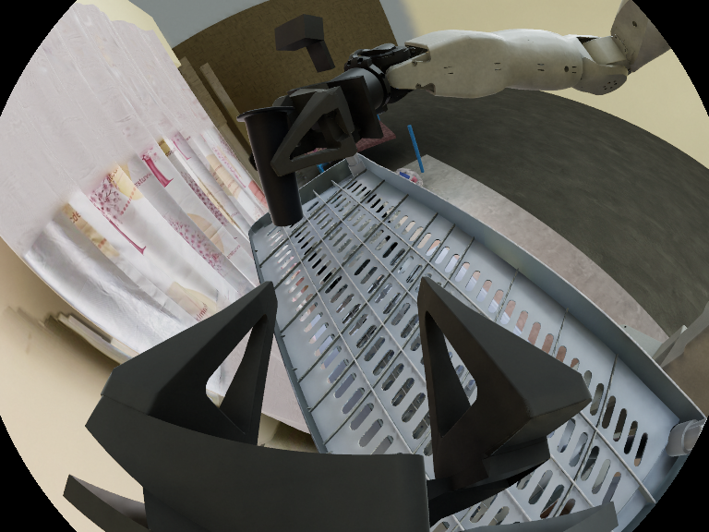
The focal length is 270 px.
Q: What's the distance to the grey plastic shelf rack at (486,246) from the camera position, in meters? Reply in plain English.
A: Looking through the camera, the grey plastic shelf rack at (486,246) is about 0.282 meters away.
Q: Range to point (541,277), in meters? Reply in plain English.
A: The camera sees point (541,277) at a depth of 0.214 meters.
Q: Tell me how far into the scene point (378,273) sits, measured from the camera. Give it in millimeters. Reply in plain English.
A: In camera coordinates, point (378,273) has a depth of 313 millimeters.
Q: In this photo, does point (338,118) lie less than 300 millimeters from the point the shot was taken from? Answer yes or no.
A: yes
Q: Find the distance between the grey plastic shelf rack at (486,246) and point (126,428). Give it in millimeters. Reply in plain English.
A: The Euclidean distance from the grey plastic shelf rack at (486,246) to point (126,428) measures 325 millimeters.
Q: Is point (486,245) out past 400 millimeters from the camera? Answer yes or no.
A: no
